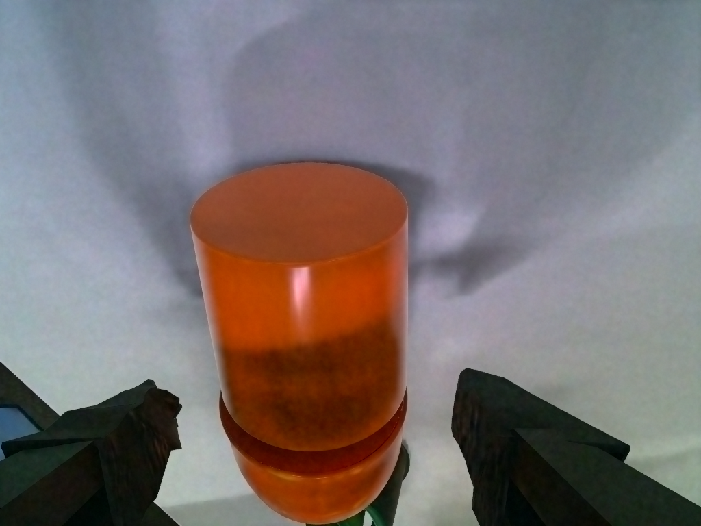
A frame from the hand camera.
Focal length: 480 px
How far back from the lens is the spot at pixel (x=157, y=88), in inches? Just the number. 3.5
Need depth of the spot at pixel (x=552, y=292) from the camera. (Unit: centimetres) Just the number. 11.6
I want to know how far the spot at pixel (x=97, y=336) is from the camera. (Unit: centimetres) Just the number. 12.4
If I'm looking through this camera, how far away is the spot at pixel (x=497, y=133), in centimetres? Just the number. 9.3
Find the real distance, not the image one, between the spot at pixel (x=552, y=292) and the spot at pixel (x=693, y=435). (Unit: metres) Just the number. 0.081
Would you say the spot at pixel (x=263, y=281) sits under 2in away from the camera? No
